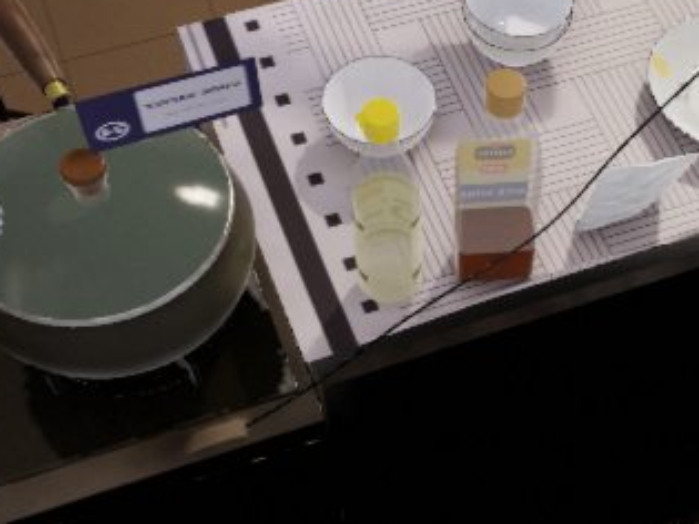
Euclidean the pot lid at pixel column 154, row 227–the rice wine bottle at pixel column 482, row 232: 11.5 inches
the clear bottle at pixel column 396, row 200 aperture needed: 2.4 inches
